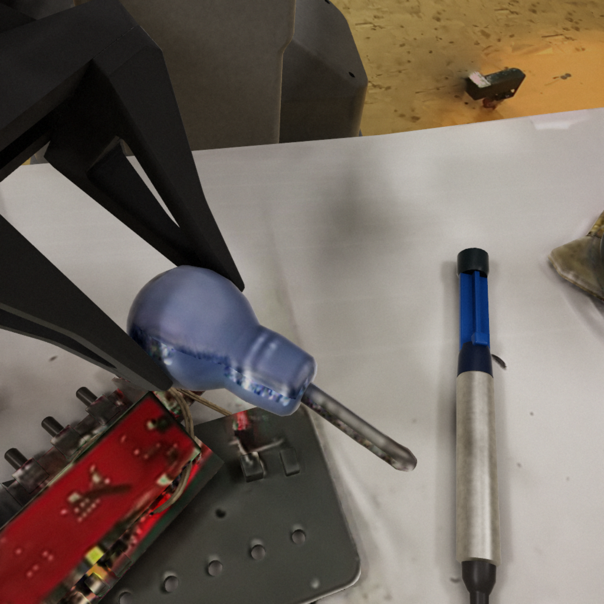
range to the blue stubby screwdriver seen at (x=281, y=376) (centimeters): 15.9
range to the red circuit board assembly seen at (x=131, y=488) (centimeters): 20.5
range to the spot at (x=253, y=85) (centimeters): 54.5
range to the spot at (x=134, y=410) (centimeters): 20.6
